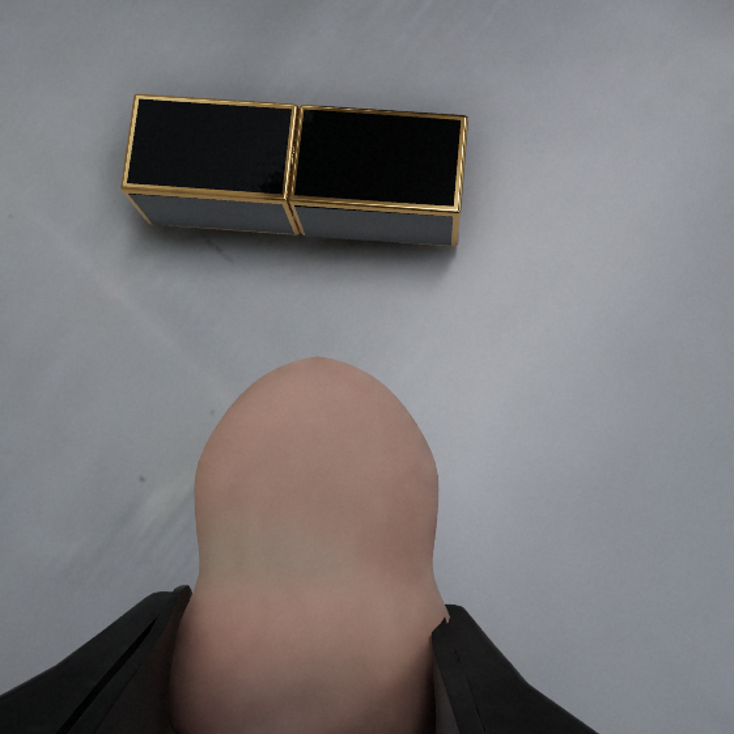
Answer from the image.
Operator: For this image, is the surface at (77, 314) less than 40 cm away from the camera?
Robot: Yes.
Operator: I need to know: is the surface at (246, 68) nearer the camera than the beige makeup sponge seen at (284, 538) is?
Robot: No.
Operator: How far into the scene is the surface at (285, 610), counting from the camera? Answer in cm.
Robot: 12.2 cm.
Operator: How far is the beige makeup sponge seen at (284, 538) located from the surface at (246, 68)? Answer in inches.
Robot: 6.2 in.
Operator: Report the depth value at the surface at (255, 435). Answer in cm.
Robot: 12.9 cm.
